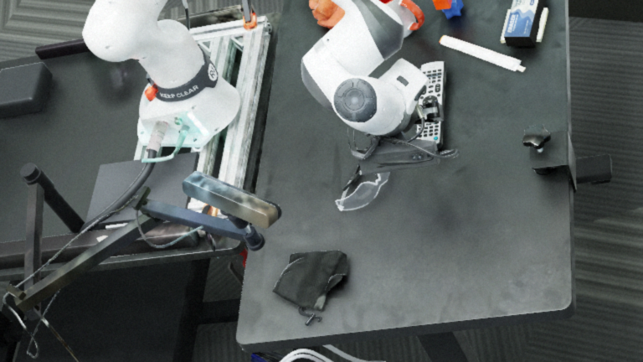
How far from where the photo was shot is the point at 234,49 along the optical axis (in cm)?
292.1

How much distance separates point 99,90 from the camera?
301.3 centimetres

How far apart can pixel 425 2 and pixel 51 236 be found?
881 mm

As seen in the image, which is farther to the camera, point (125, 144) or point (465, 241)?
point (125, 144)

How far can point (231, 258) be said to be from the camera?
12.037ft

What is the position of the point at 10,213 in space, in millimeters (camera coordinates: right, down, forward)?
(-651, 67, 2887)

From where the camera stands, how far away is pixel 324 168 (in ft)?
8.523

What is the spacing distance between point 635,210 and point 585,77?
1.483ft

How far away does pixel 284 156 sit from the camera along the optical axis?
8.705 ft

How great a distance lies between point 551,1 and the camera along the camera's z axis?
2649mm

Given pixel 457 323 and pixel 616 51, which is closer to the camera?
pixel 457 323

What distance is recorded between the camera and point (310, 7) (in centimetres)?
287.8

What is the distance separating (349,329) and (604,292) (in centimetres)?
103.1

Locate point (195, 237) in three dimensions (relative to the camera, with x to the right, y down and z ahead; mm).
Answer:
(-240, 108, 2629)

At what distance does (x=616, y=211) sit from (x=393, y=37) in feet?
4.278

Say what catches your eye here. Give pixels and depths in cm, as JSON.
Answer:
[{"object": "rectangular block", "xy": [524, 19], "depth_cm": 259.5}, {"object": "black table clamp", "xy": [547, 153], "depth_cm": 237.7}, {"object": "clear safety glasses", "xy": [372, 188], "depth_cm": 249.8}, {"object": "long white stick", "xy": [500, 60], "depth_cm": 259.6}]

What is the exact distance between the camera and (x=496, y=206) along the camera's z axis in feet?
7.892

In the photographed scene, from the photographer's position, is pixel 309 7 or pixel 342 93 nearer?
pixel 342 93
